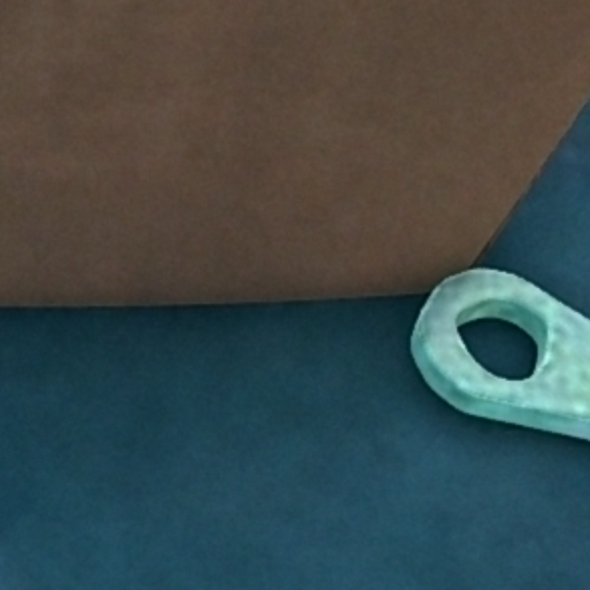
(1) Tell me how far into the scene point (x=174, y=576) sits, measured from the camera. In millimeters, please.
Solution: 280 mm
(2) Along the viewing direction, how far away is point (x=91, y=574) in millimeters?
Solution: 277 mm
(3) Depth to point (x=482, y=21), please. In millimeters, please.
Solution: 244 mm
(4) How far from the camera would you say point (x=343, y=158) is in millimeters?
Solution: 272 mm
